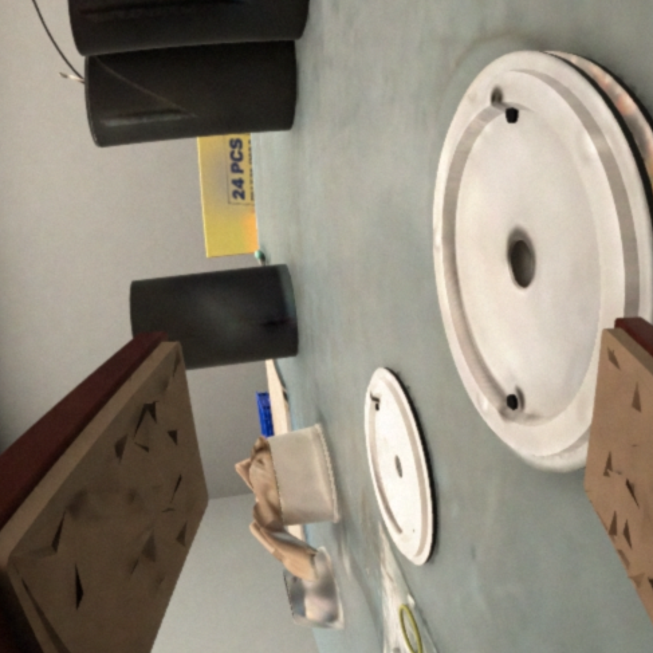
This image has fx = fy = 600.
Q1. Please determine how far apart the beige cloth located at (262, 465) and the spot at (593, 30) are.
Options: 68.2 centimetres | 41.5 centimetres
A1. 41.5 centimetres

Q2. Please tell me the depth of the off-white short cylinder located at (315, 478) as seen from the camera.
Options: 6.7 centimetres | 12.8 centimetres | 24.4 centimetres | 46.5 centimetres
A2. 46.5 centimetres

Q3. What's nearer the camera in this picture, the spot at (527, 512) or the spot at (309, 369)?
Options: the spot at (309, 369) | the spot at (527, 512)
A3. the spot at (527, 512)

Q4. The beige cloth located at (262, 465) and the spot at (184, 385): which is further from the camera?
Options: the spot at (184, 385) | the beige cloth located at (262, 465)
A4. the beige cloth located at (262, 465)

